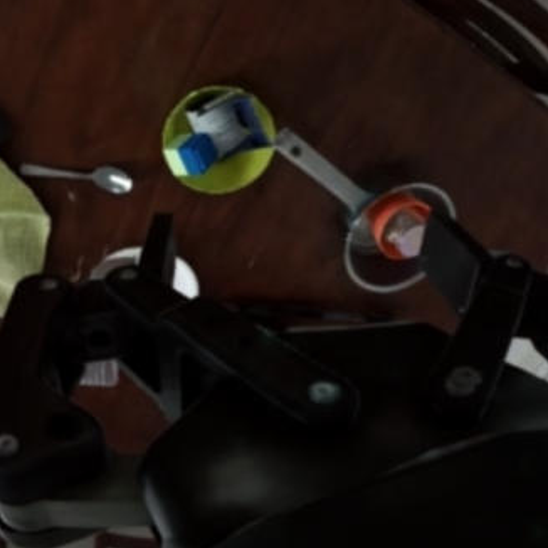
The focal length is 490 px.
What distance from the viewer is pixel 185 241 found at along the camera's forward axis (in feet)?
1.994

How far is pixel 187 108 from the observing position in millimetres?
474

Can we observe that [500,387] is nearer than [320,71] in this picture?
Yes

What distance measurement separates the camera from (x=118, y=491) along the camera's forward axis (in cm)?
7.1

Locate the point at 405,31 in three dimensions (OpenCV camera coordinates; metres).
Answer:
(0.164, -0.279, 0.514)

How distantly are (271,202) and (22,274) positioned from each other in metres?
0.327

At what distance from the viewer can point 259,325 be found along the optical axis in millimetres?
690

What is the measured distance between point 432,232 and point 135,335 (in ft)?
0.331

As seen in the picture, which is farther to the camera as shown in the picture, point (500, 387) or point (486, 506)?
point (500, 387)

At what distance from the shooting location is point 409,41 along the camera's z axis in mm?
523

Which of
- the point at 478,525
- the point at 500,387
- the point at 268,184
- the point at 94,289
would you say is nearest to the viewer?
the point at 478,525

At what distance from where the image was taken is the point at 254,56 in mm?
491

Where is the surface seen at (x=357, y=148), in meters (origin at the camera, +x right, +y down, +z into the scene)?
(0.105, -0.153, 0.590)

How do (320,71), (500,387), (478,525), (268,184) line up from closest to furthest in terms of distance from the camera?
(478,525), (500,387), (320,71), (268,184)

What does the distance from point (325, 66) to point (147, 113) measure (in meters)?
0.211

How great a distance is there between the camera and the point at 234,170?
0.545 meters

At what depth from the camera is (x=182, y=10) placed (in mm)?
444

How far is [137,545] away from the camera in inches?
40.80

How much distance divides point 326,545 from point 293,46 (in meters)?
0.530

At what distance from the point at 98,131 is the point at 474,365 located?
1.656ft

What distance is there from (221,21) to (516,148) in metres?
0.478

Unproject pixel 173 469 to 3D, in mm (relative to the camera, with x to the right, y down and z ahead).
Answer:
(-14, 31, 70)

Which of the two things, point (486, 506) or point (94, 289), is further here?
point (94, 289)
